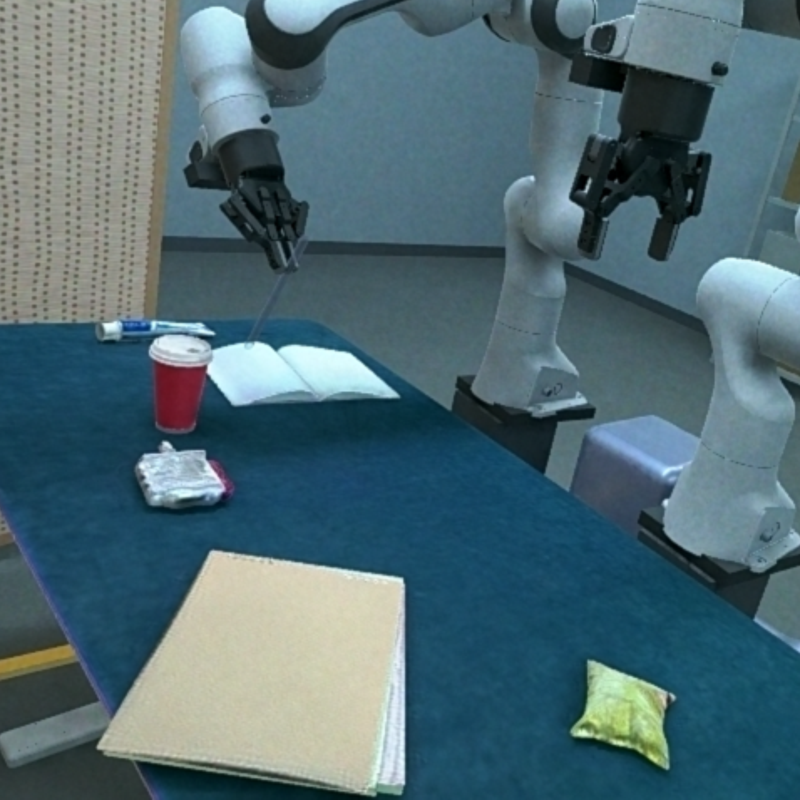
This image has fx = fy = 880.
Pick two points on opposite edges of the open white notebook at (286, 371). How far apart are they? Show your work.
Real size: about 28.7 cm
Edges: (209, 375), (368, 368)
Size in pixels = sqrt((368 - 209)^2 + (375 - 368)^2) = 159 px
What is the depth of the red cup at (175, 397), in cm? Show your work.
Real size: about 6.0 cm
Edges: (154, 396), (200, 399)
Size in pixels = sqrt((200 - 154)^2 + (399 - 396)^2) = 46 px
Distance from the camera = focal length * real size / size in pixels = 880 * 6.0 / 46 = 114.8 cm
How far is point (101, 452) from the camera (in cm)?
112.9
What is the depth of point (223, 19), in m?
1.121
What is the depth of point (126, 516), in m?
1.011
